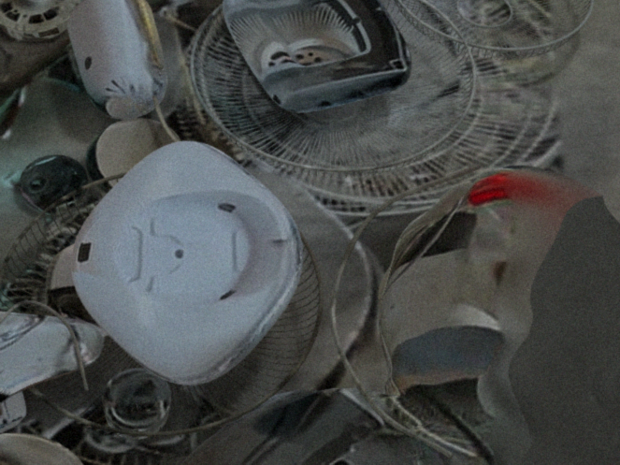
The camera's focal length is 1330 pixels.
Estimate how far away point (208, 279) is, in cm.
131.4
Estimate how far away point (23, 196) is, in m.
1.50
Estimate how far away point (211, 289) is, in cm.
130.6
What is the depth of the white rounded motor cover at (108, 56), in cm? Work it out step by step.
Physical size ≈ 10.1 cm
Opposite edges: (77, 65), (160, 43)
Size in the image = √((160 - 77)² + (65 - 43)²) = 86 px
Distance from the camera = focal length × physical size / size in the image = 1330 × 10.1 / 86 = 156.2 cm
